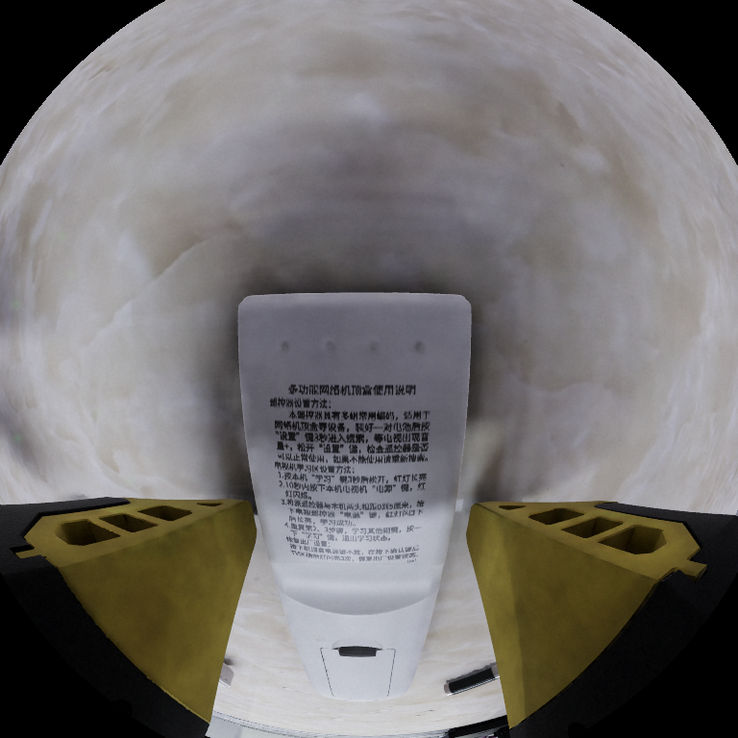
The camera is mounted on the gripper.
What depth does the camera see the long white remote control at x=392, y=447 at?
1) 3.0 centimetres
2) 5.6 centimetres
2) 5.6 centimetres
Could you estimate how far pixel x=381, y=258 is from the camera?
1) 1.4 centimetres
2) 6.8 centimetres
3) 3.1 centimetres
2) 6.8 centimetres
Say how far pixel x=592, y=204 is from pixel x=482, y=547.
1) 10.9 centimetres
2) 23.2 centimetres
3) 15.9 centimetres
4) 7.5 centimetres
1) 10.9 centimetres
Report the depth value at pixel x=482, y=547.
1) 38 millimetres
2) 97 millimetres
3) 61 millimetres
3) 61 millimetres
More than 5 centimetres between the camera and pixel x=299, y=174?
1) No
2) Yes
2) Yes
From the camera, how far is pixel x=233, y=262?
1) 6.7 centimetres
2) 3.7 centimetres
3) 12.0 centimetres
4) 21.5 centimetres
1) 6.7 centimetres
